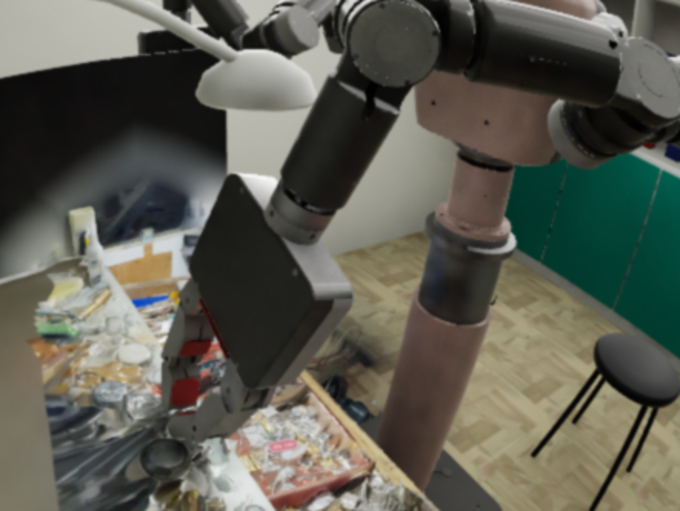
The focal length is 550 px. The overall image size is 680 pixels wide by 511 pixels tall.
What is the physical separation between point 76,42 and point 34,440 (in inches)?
60.86

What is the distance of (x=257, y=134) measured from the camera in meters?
2.242

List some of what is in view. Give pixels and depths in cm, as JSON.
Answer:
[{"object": "stool", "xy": [626, 365], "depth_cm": 155.3}]

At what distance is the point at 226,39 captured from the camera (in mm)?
850

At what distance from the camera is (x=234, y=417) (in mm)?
449

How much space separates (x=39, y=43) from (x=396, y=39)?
165.5cm

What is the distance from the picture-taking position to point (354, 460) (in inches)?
25.76

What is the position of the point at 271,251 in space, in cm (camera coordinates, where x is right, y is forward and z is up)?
(-4.9, 38.6, 0.3)

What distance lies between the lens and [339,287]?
1.228 feet

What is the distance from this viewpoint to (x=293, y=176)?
1.183 ft

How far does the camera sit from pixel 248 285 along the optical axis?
16.04 inches

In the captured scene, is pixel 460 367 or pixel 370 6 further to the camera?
pixel 460 367

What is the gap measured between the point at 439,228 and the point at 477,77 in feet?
1.828

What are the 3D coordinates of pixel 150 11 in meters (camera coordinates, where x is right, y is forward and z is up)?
(-0.141, 0.397, 0.204)

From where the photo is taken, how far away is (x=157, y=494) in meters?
0.450

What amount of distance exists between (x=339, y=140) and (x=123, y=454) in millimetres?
363
